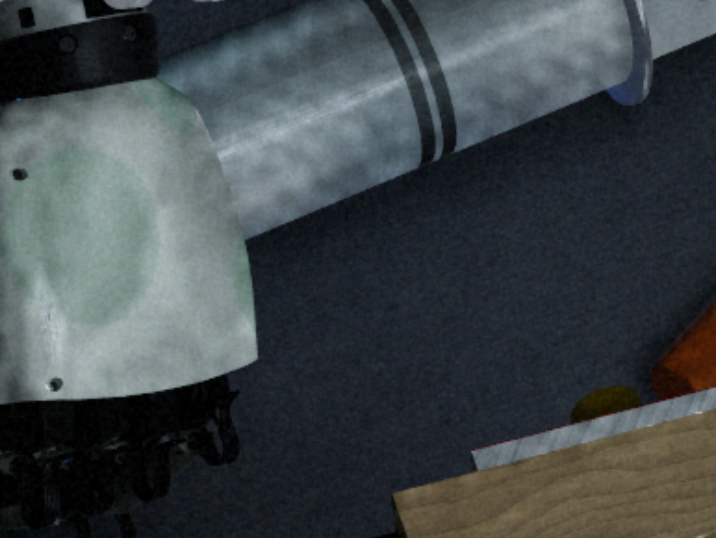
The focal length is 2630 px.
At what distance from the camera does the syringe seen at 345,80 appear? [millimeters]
It's about 863 mm away.

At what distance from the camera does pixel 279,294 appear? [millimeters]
It's about 889 mm away.

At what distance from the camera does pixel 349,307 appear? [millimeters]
It's about 883 mm away.

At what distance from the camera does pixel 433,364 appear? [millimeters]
It's about 865 mm away.

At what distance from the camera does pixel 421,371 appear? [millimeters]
It's about 864 mm away.

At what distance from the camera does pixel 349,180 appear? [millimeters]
It's about 878 mm away.

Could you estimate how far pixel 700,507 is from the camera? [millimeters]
Around 611 mm.

